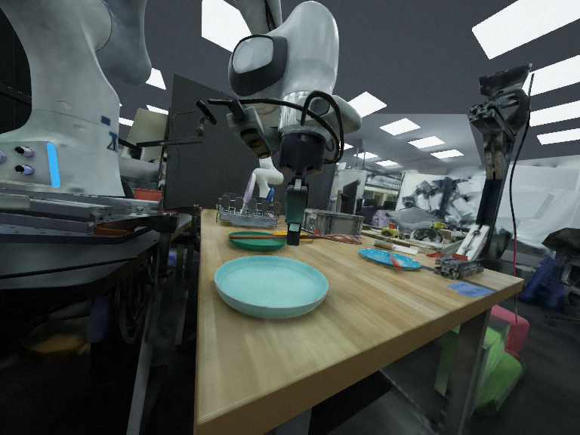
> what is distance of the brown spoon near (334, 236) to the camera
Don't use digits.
Twenty-eight centimetres.
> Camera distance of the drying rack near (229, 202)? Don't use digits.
Seventy-seven centimetres.
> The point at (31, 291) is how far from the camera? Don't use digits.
Fifteen centimetres.
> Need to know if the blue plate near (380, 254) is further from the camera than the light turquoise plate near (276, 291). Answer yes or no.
Yes.
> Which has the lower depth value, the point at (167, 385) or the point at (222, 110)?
The point at (167, 385).
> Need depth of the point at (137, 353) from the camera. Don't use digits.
Forty-six centimetres.
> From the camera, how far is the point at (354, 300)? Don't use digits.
Twenty-eight centimetres.
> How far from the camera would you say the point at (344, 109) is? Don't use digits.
Twenty-one centimetres.
